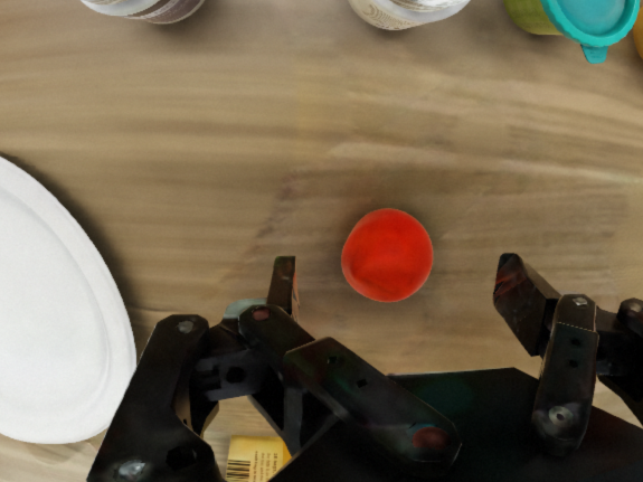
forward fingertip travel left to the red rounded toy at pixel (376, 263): 0.03 meters
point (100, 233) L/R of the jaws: left
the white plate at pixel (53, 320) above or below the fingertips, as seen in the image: below
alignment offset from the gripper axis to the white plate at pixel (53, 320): 0.19 meters to the left, then 0.07 meters down
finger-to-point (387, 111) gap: 0.09 meters
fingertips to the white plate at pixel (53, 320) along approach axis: 0.07 meters
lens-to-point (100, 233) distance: 0.24 meters
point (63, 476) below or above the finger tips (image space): below
